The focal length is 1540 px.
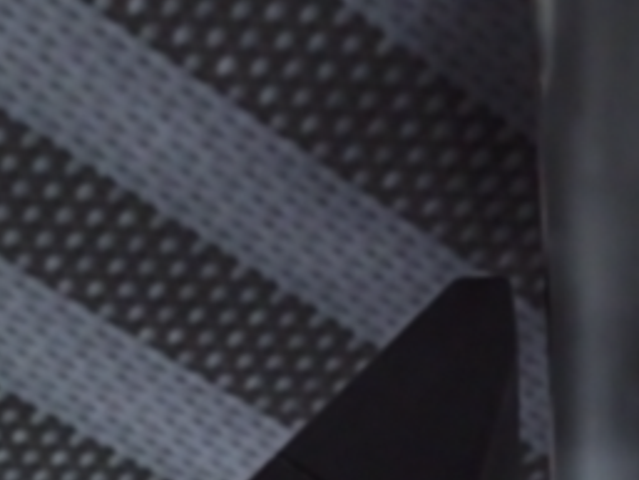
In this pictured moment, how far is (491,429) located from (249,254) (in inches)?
1.64

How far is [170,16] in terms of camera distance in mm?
108

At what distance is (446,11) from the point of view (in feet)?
0.349

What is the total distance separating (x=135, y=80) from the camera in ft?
0.365

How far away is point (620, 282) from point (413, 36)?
23 millimetres

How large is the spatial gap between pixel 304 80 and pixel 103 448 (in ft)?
0.129

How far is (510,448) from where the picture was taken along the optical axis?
3.59 inches

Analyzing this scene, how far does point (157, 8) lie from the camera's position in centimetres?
10.8

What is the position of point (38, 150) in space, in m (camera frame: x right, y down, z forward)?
(-0.021, -0.007, 0.115)

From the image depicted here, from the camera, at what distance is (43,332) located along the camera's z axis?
0.124 meters

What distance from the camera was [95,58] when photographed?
0.362 ft

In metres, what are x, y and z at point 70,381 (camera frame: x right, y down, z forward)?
(-0.020, 0.011, 0.127)

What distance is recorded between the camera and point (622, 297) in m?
0.102

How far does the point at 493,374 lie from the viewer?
0.088 m

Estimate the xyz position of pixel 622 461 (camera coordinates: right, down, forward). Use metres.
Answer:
(0.022, 0.016, 0.109)
